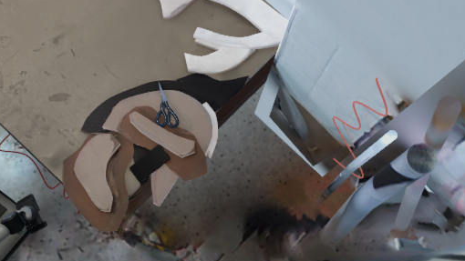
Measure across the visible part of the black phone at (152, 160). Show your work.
Real size ≈ 16.2 cm
Edge pixels: (134, 175), (165, 151)
Size in pixels = √((165 - 134)² + (175 - 151)²) = 39 px
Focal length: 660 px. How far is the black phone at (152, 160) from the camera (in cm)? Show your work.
Distance = focal length · real size / size in pixels = 660 · 16.2 / 39 = 274.2 cm
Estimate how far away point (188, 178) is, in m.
2.785
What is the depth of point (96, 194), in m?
2.722
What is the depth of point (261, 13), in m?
3.021
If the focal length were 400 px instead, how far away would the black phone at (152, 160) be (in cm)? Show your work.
Distance = focal length · real size / size in pixels = 400 · 16.2 / 39 = 166.2 cm
